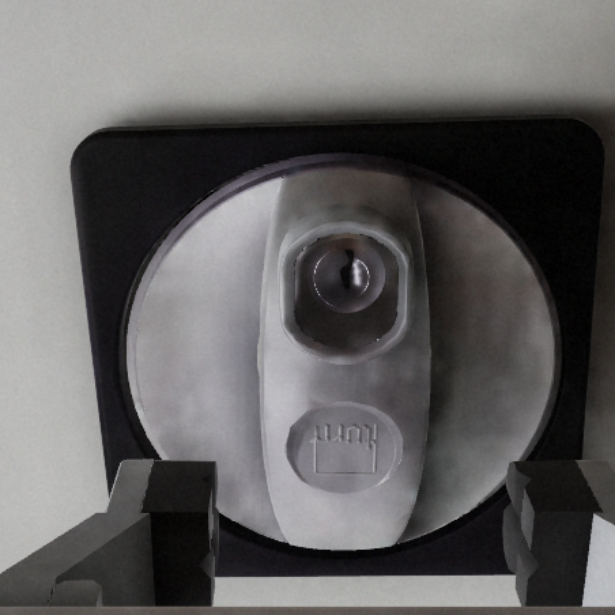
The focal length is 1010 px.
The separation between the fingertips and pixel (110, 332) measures fifty-one millimetres.
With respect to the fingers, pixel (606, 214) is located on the right.
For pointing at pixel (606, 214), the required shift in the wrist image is up.
